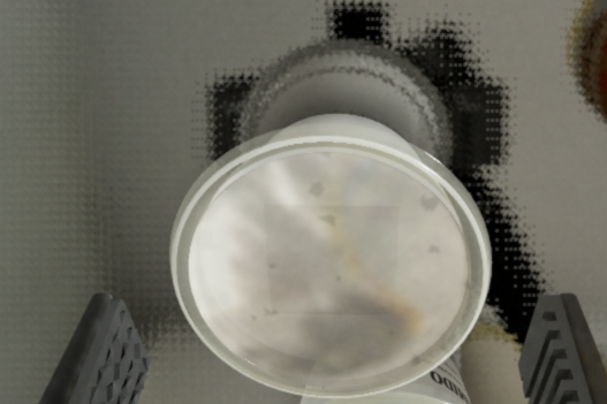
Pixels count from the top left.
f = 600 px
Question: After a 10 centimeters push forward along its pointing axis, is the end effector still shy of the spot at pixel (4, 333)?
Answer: no

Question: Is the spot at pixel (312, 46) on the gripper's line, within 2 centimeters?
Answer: no

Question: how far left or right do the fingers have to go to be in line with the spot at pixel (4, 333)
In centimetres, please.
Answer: 11.0 centimeters left

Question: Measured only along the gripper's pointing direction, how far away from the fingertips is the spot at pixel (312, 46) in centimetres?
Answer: 6.3 centimeters

